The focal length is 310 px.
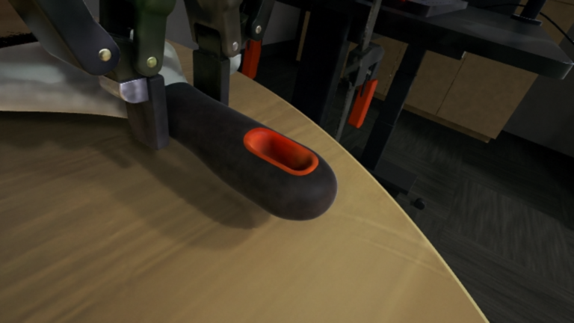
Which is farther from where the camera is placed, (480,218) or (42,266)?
(480,218)

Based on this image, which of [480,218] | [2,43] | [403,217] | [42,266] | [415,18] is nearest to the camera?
[42,266]

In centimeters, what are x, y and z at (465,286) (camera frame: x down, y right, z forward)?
(43.8, 62.4, 108.5)

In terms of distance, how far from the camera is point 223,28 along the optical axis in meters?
0.150

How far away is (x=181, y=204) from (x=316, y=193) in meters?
0.078

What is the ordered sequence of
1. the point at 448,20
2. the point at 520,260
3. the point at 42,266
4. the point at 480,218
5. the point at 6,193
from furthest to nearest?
the point at 480,218
the point at 520,260
the point at 448,20
the point at 6,193
the point at 42,266

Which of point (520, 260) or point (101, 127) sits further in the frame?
point (520, 260)

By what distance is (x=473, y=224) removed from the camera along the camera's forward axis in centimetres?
137.6

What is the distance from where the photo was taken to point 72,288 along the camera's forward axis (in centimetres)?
11.9

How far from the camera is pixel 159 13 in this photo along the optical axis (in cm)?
11.7

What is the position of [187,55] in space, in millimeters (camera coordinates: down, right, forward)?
(-118, -111, 346)

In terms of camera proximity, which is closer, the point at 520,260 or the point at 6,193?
the point at 6,193

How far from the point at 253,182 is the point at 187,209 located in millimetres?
51

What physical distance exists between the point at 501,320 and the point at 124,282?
1.247 m

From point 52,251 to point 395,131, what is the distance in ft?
6.757

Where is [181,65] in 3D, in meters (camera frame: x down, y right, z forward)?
(-0.099, -0.108, 0.320)

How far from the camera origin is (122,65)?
0.120 meters

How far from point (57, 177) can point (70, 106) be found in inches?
1.50

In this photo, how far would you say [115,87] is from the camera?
12.5 centimetres

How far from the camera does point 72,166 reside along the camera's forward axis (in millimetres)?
172

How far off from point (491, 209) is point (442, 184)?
0.794 feet

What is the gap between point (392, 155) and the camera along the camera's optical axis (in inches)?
68.54

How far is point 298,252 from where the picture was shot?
0.503ft
